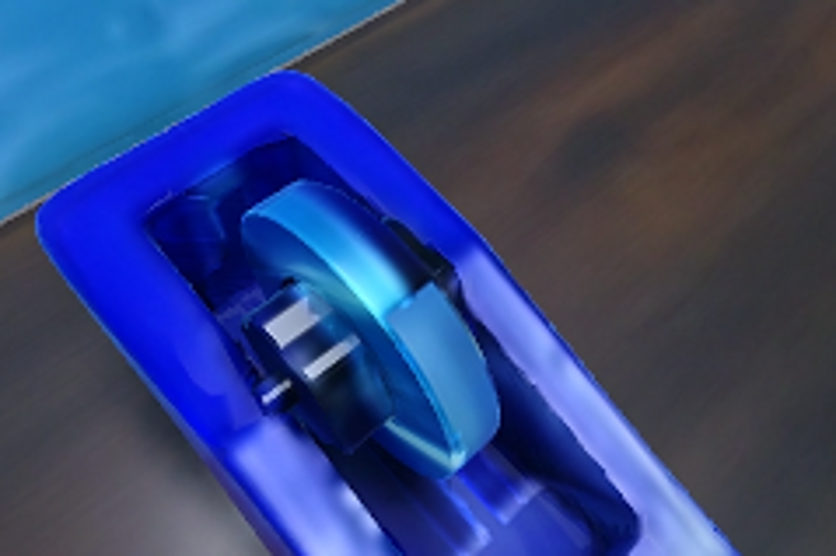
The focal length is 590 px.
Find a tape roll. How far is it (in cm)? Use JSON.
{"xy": [348, 351], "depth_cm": 7.2}
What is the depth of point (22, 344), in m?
0.164
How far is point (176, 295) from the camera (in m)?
0.085
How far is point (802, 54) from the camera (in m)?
0.216
